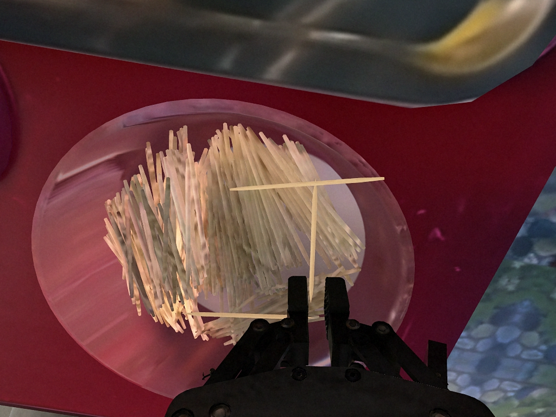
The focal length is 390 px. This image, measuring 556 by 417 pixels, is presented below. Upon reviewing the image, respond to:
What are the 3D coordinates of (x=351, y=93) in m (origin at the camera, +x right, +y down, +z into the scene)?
(0.026, -0.041, 0.138)

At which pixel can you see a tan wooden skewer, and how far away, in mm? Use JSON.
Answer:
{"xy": [311, 280], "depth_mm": 179}

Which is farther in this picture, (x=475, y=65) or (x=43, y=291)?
(x=43, y=291)

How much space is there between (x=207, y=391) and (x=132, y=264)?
0.261 ft

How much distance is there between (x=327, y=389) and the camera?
0.114m

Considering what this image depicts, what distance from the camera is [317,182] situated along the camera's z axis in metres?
0.137

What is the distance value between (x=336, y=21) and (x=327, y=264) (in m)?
0.101

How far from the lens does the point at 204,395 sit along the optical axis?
113mm

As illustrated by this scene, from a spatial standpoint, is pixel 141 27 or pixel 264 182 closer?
pixel 141 27

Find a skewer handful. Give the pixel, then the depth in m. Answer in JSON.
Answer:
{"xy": [258, 246], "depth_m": 0.174}

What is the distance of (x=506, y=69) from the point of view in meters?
0.132

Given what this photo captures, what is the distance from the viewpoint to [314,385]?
11.5 cm

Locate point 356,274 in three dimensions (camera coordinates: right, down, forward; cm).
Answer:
(3.7, 3.1, 18.3)

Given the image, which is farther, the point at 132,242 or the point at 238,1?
the point at 132,242

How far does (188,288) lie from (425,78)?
0.131 m

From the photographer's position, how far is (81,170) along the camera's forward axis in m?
0.140

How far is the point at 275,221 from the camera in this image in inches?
6.69

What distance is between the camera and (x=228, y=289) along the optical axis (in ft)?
0.611

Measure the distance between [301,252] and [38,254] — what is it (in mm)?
104
